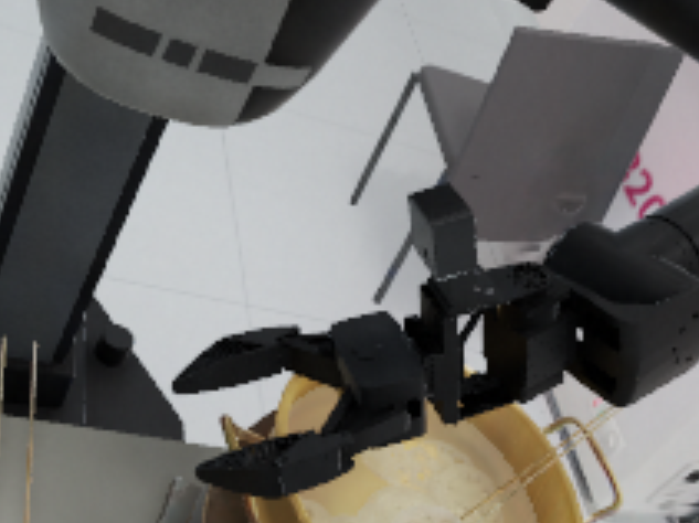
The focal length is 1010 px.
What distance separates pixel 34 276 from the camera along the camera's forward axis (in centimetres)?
129.4

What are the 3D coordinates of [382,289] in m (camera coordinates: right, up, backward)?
(0.081, -0.070, -2.470)

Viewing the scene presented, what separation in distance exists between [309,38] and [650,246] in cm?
31.8

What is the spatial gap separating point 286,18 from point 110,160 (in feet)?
1.459

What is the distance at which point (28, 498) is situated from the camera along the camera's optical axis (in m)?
0.884

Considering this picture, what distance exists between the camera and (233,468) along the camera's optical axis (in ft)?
2.019

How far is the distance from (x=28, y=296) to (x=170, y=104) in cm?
56.4

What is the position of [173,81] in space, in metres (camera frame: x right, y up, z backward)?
(-0.143, 0.146, -0.834)

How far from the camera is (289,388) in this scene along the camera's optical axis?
2.871 ft

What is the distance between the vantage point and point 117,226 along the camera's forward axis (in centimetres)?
125.9

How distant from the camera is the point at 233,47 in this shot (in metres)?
0.815

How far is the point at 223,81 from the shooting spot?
84.1 cm

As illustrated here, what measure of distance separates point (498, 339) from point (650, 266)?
11.9 cm

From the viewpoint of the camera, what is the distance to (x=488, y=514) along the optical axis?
0.922 m

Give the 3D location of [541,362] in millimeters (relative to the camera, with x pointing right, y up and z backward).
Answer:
(134, -71, -701)

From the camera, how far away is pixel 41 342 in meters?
1.386
